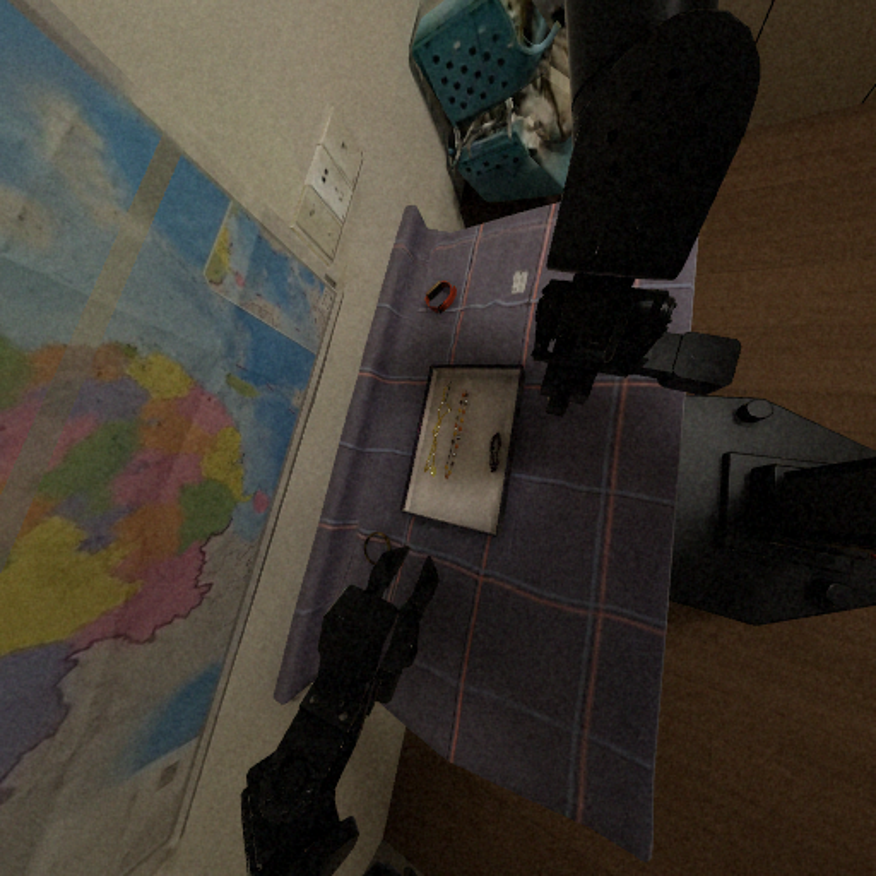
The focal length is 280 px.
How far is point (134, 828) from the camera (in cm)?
39.3
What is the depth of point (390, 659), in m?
0.27
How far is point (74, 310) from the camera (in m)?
0.29
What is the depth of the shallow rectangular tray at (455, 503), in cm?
54.8
